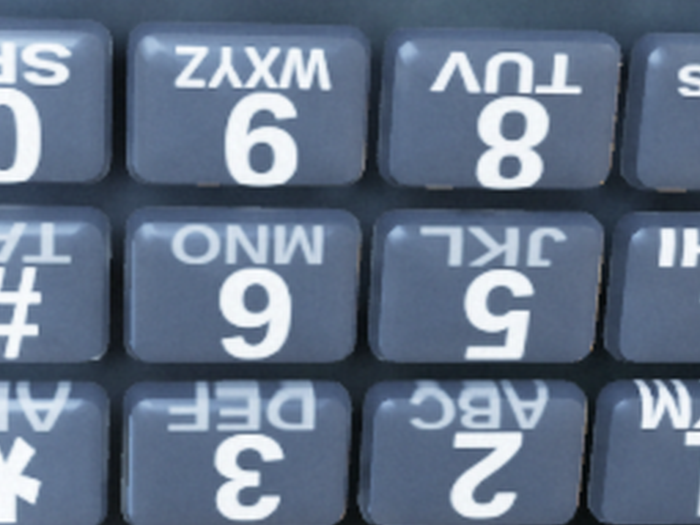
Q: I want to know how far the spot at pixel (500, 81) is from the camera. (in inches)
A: Around 2 in
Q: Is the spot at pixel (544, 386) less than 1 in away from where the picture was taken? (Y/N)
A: N
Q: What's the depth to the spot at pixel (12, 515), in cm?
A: Around 6 cm
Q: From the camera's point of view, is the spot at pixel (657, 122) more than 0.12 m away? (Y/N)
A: N
